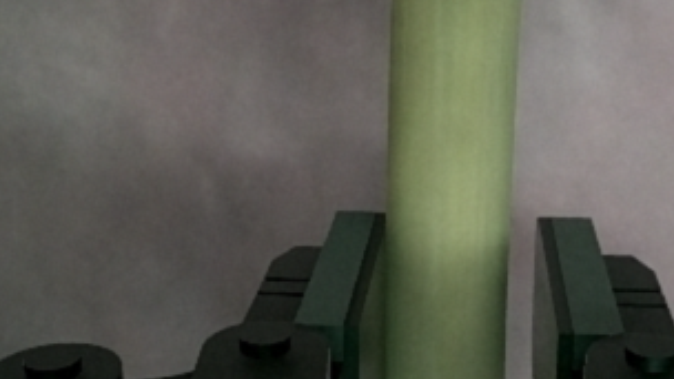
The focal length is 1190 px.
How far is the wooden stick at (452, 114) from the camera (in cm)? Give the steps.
True span ≈ 1.5 cm
Edge pixels: (388, 111), (513, 117)
Span in the image = √((513 − 388)² + (117 − 111)²) = 125 px
Depth = focal length × true span / span in the image = 1190 × 1.5 / 125 = 14.3 cm
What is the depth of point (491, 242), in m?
0.143
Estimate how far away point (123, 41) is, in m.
0.194
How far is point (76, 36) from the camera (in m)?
0.195
